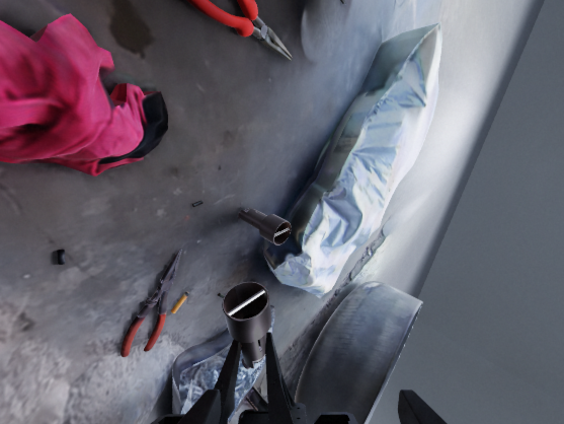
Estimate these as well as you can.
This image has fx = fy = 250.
**Question:** how far away is the white sack at (316, 253) from the camera in this shot
Roughly is fine.
**Answer:** 51 cm

**Question:** What is the distance between the camera and the spot at (304, 142)? Roughly is fine.
**Answer:** 52 cm

**Question:** Along the viewing direction, how far away is the spot at (153, 19)? Roughly is fine.
**Answer:** 26 cm

**Question:** Which one is closer up, the spot at (377, 144) or the red-handled needle-nose pliers at (168, 280)?
**Answer:** the red-handled needle-nose pliers at (168, 280)

**Question:** How far is the pink rag at (14, 85) from where the picture was taken? Roughly is fine.
**Answer:** 17 cm

**Question:** Let me know the depth of the spot at (449, 90). Roughly is fine.
**Answer:** 129 cm

**Question:** What's the 3D distance the white sack at (316, 253) to the red-handled needle-nose pliers at (168, 280)? Roughly is fine.
**Answer:** 27 cm

